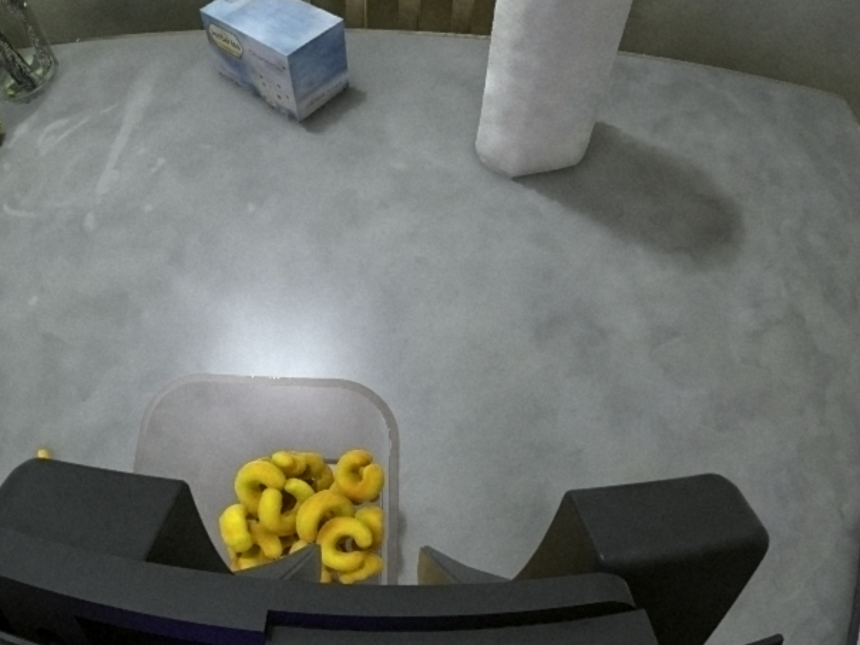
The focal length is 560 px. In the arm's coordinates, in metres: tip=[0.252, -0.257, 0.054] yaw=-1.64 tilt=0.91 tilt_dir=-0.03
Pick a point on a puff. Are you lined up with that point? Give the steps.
Puff: pixel (301, 489)
Where the gripper would land if lowered vertically: (380, 561)
Offset right in the picture ≈ -0.044 m
Offset up in the picture ≈ 0.038 m
Picture right, in the arm's axes = (cos(yaw), sin(yaw)) = (cos(-1.64), sin(-1.64)) = (-0.069, -0.998)
Picture up, in the arm's axes = (-sin(yaw), cos(yaw)) = (0.998, -0.069)
Move = offset right * picture right + offset up * picture up = -0.044 * (-0.069, -0.998) + 0.038 * (0.998, -0.069) = (0.041, 0.041) m
Target = tip + move = (0.252, -0.257) + (0.041, 0.041) = (0.293, -0.216) m
Distance to move = sqrt(0.041^2 + 0.041^2) = 0.058 m
Lined up (within 0.02 m)? 0.058 >= 0.02, so no
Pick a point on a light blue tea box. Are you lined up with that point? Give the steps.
Light blue tea box: pixel (296, 81)
Where the gripper would land if lowered vertically: (380, 561)
Offset right in the picture ≈ -0.078 m
Offset up in the picture ≈ 0.361 m
Picture right, in the arm's axes = (cos(yaw), sin(yaw)) = (cos(-1.64), sin(-1.64)) = (-0.069, -0.998)
Picture up, in the arm's axes = (-sin(yaw), cos(yaw)) = (0.998, -0.069)
Move = offset right * picture right + offset up * picture up = -0.078 * (-0.069, -0.998) + 0.361 * (0.998, -0.069) = (0.366, 0.053) m
Target = tip + move = (0.252, -0.257) + (0.366, 0.053) = (0.618, -0.204) m
Distance to move = sqrt(0.366^2 + 0.053^2) = 0.370 m
Lined up (within 0.02 m)? 0.370 >= 0.02, so no
